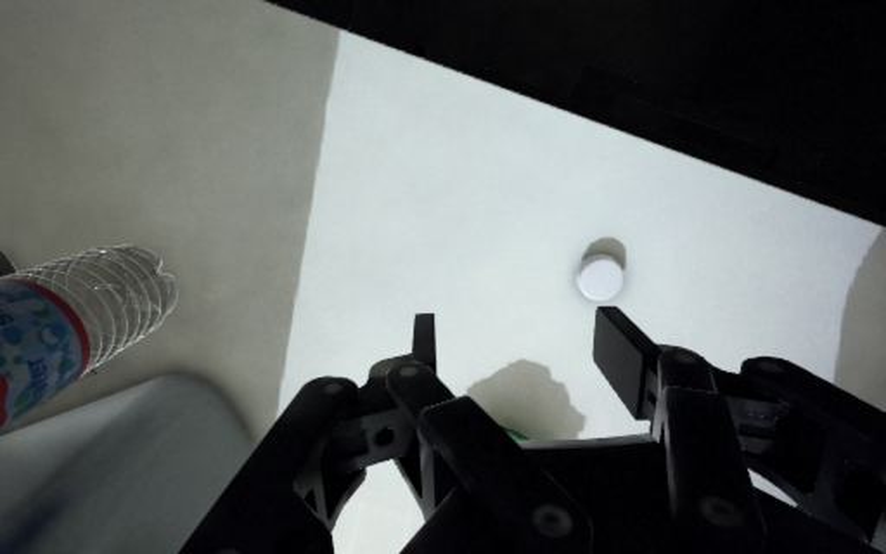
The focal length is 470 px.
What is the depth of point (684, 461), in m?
0.081
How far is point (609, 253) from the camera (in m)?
0.310
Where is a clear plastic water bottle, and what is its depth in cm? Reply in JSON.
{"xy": [44, 354], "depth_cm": 21.3}
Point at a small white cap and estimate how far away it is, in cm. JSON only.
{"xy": [608, 272], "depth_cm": 30.5}
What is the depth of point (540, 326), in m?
0.328
